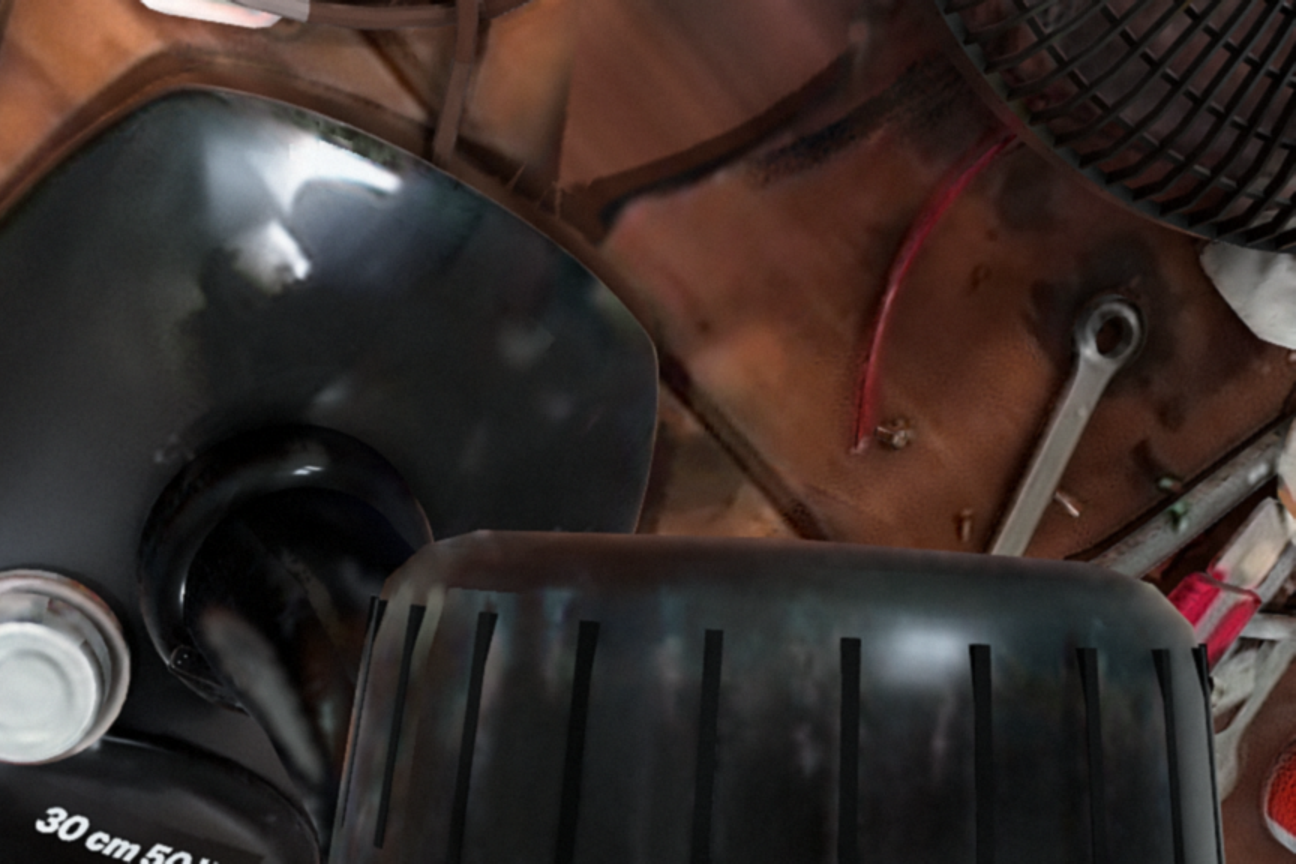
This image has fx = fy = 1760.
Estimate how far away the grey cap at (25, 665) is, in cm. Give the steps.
Physical size ≈ 4.6 cm
Edges: (25, 570), (25, 764)
Size in the image = 764 − 570 = 194 px
Depth = focal length × physical size / size in the image = 1760 × 4.6 / 194 = 41.7 cm
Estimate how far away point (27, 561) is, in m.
0.42
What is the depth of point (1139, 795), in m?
0.16
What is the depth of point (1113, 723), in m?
0.16
